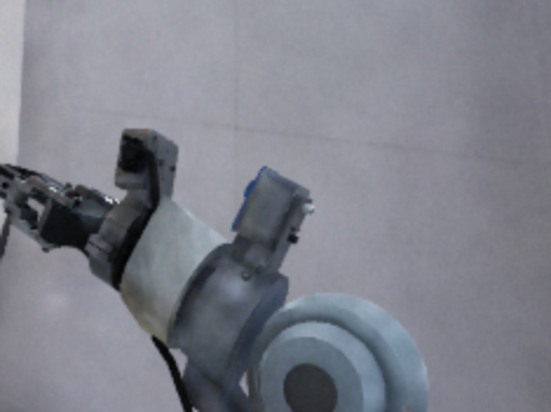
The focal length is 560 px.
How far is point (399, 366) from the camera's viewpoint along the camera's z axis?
0.293m

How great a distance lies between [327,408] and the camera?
28.0 centimetres

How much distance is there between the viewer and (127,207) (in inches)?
13.90

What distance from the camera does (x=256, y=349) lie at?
31.7 cm

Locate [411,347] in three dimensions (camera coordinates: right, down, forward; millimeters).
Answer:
(67, 72, 311)

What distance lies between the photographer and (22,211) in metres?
0.354

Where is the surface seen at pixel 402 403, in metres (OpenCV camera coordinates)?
(0.057, 0.094, 0.290)

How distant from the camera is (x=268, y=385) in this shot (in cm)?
29.3

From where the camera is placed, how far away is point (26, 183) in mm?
354

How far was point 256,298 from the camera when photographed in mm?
315

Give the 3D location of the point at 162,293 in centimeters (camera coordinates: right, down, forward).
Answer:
(-6.6, 5.1, 32.1)

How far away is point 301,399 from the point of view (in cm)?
28.4
